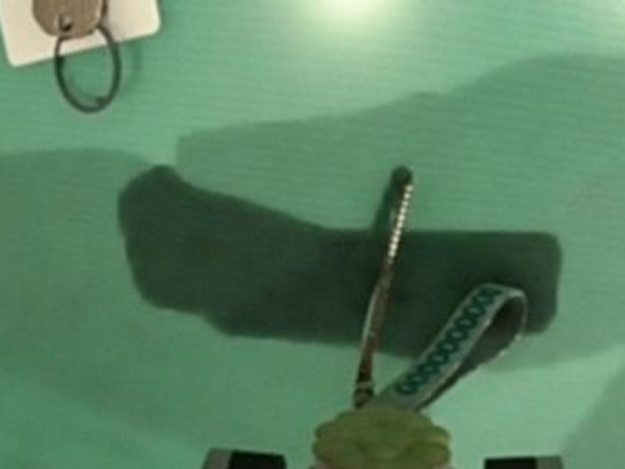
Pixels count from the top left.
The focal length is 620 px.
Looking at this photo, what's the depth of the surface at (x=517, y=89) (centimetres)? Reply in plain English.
Maybe 15 centimetres.

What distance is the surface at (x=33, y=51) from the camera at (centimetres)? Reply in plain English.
I'd say 16 centimetres.

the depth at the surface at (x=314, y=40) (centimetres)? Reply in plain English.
The surface at (x=314, y=40) sits about 15 centimetres away.

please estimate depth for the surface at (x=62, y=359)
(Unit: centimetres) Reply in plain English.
23 centimetres, roughly.

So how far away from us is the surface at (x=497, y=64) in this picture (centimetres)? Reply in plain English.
Maybe 15 centimetres.

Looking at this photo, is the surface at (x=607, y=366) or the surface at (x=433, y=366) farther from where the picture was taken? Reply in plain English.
The surface at (x=607, y=366) is further.

